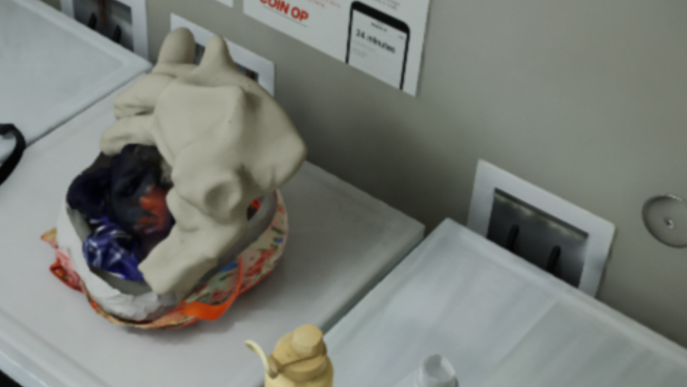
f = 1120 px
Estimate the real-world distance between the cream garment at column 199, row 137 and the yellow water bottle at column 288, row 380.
Roughly 0.4 m.
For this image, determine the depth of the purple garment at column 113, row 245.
Roughly 1.7 m.
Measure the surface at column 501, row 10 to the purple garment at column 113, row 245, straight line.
Roughly 0.7 m.
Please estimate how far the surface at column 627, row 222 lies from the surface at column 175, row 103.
Roughly 0.8 m.
